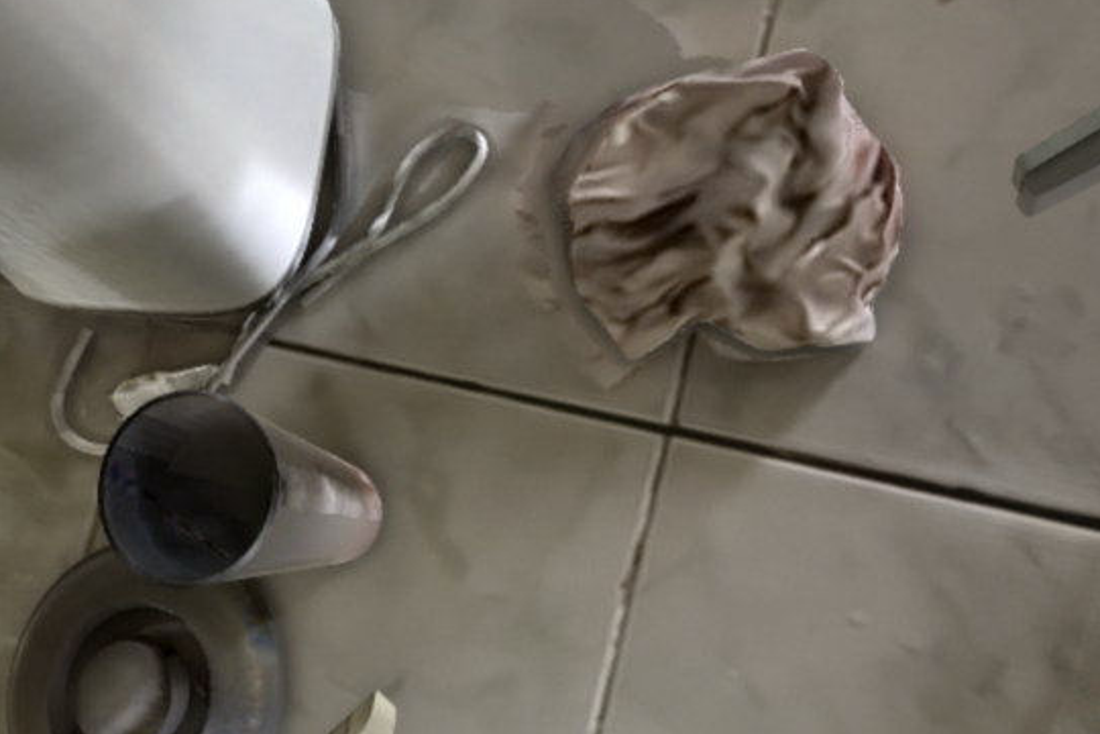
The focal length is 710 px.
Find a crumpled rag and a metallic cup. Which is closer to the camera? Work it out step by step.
Crumpled rag: pixel (644, 194), depth ~ 29.2 cm
Metallic cup: pixel (161, 512), depth ~ 25.5 cm
Compare the depths: 25.5 < 29.2
Closer to the camera: metallic cup
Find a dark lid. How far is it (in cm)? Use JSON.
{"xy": [163, 673], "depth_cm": 31.0}
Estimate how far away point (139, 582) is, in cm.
32.1
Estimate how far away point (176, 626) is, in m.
0.323
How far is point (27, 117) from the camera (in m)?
0.224
